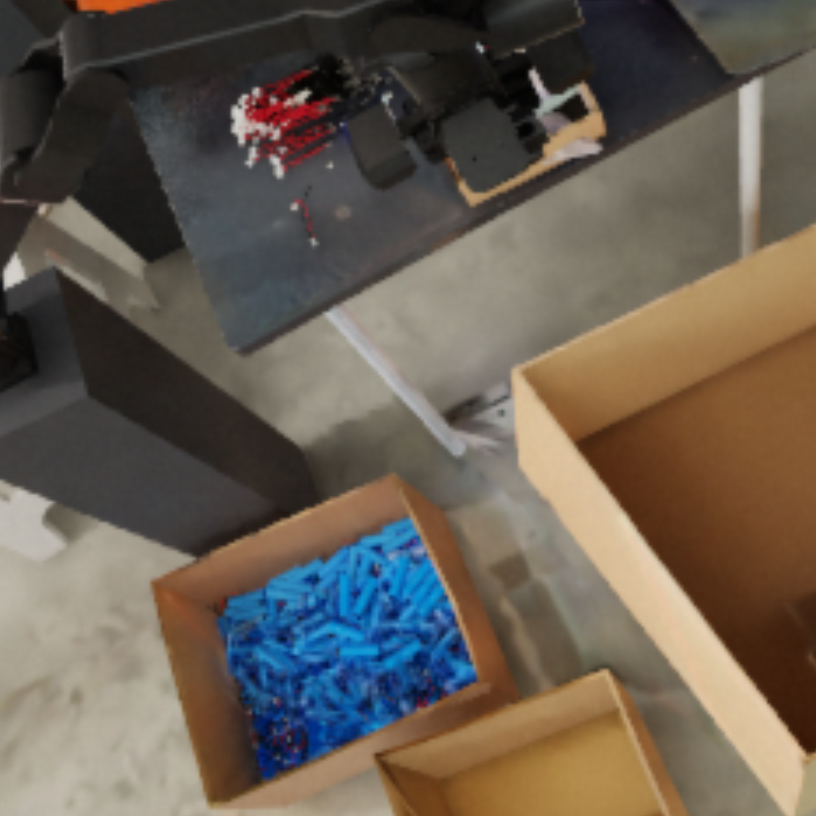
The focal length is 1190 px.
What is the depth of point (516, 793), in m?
1.453
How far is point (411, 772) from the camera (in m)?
1.382
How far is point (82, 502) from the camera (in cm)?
124.8
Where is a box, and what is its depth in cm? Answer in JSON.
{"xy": [211, 754], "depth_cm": 138.0}
